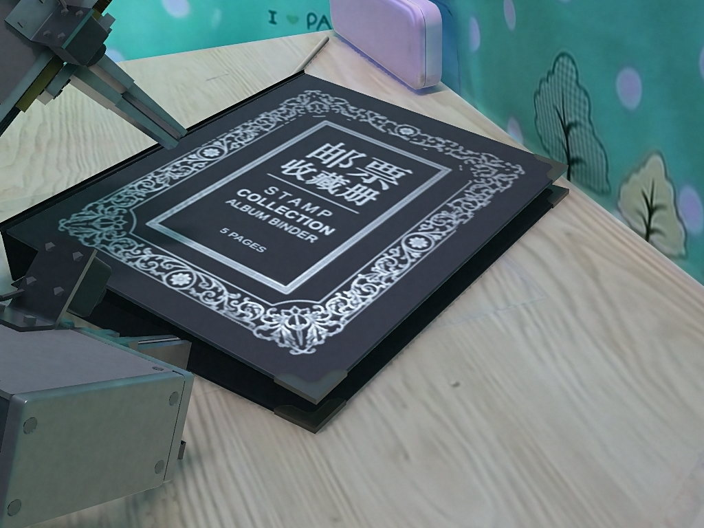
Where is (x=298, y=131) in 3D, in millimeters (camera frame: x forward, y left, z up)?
(728, 42, 104)

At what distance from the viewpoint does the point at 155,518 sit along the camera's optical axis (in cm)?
45.2

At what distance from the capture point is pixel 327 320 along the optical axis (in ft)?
1.78

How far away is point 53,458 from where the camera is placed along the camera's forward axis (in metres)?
0.30

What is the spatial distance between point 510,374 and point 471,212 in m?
0.15

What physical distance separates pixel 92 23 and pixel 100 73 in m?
0.06

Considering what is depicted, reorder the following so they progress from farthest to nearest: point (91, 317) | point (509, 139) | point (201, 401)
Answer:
point (509, 139)
point (91, 317)
point (201, 401)

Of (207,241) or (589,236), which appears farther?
(589,236)

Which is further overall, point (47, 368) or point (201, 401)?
point (201, 401)

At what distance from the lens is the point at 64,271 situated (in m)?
0.38

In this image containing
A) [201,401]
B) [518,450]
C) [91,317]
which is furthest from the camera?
[91,317]

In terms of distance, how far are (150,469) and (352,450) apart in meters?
0.16

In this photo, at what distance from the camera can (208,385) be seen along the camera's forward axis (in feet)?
1.76

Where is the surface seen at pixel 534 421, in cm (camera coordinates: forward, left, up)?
(50.2, -9.9, -8.5)

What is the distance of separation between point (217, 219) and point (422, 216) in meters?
0.14

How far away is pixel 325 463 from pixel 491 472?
0.279 ft

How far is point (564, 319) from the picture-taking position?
1.897 feet

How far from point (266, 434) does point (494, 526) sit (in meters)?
0.13

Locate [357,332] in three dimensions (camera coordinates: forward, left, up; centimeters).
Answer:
(53.5, -0.3, -3.9)

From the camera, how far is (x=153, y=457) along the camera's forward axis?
1.122 ft

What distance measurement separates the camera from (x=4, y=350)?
1.066 feet

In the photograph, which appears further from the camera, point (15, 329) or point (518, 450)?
point (518, 450)

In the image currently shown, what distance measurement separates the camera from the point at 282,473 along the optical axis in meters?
0.47
